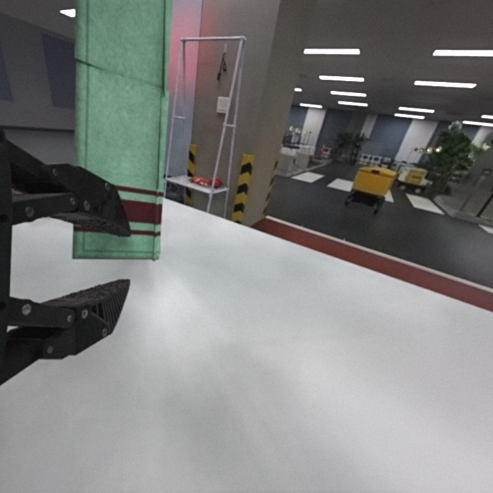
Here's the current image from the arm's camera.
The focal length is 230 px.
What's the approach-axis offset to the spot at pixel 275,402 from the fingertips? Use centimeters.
Something like 3.3 cm.
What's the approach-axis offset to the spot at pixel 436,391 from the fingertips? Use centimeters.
Something like 7.6 cm.
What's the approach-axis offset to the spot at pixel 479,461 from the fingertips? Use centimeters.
Something like 2.4 cm.
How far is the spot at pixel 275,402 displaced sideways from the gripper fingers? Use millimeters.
131 mm right or so.
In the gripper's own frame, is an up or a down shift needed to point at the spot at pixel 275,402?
To aim directly at the spot at pixel 275,402, the end effector must shift, in its own frame, down.
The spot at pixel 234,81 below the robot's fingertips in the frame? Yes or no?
No.
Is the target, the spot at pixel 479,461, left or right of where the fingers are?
Right, that's it.
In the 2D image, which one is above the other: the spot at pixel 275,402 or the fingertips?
In the 2D image, the fingertips are above the spot at pixel 275,402.
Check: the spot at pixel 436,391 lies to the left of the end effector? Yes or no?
No.
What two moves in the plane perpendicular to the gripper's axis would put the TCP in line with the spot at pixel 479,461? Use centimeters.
Move the gripper 29.9 cm right and 17.2 cm down.
